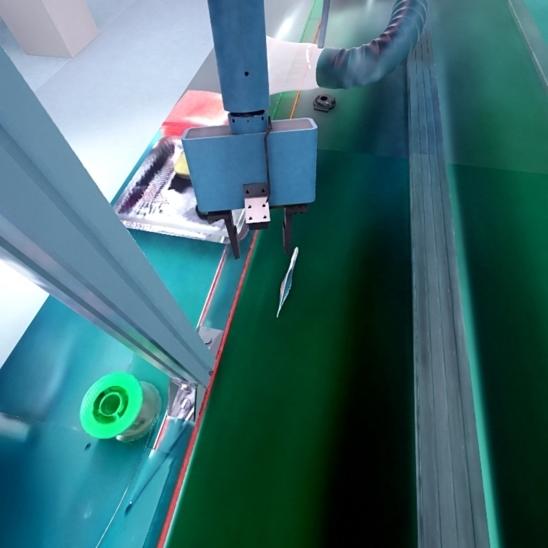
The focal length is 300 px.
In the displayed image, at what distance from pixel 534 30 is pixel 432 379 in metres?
1.08

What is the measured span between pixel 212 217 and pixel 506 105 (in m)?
0.74

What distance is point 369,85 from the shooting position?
0.73 m

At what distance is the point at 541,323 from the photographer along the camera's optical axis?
1.350 ft

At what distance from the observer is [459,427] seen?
338mm

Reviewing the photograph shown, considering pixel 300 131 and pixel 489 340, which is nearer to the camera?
pixel 300 131

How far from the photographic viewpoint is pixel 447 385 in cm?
36.1

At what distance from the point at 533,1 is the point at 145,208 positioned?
53.13 inches

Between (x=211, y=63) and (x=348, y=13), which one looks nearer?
(x=211, y=63)

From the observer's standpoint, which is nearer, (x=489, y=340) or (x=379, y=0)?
(x=489, y=340)

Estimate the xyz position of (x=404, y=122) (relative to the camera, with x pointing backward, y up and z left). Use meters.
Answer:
(-0.650, 0.331, -0.285)

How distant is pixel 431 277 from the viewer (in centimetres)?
43.7

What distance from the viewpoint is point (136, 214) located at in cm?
52.6

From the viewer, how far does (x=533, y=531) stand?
11.87 inches

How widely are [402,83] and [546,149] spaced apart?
1.130ft

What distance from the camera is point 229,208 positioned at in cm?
35.5

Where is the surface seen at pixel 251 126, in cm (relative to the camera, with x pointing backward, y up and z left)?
(-30.0, 14.9, 2.3)
